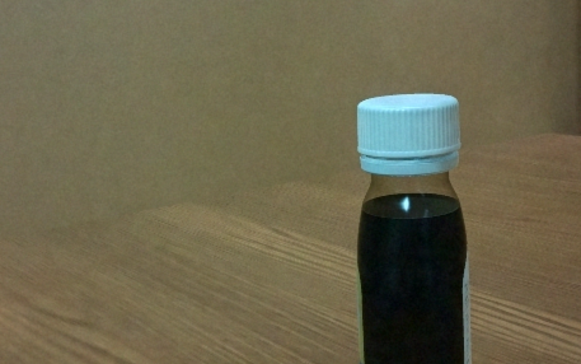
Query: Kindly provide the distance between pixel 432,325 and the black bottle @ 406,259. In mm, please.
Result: 20
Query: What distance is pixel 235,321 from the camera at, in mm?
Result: 434
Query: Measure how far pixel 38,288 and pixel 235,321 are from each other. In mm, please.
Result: 127
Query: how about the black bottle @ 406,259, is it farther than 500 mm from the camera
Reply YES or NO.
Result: NO
